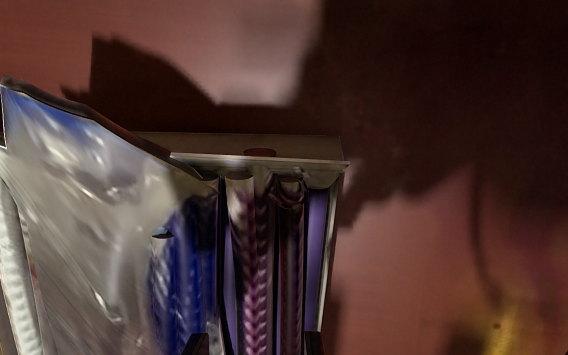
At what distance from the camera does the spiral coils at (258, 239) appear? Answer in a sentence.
Its depth is about 17 centimeters.
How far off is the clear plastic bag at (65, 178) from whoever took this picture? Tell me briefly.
Roughly 16 centimeters.
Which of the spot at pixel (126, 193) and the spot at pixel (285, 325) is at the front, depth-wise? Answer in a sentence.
The spot at pixel (126, 193) is the nearer one.
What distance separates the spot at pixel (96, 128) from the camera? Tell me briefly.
Roughly 15 centimeters from the viewpoint.
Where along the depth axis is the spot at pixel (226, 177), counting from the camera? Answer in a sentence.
Its depth is about 16 centimeters.
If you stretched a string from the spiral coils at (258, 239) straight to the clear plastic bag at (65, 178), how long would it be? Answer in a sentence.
That's roughly 9 centimeters.
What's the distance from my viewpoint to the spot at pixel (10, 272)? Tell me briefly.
Maybe 19 centimeters.
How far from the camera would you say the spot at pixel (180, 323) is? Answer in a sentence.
It's roughly 19 centimeters from the lens.
